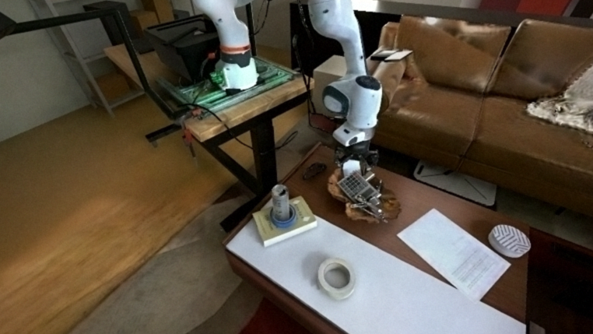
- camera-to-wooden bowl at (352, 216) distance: 97.1 centimeters.
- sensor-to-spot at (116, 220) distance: 151.3 centimeters.
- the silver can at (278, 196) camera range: 85.0 centimeters.
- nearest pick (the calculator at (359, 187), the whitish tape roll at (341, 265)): The whitish tape roll.
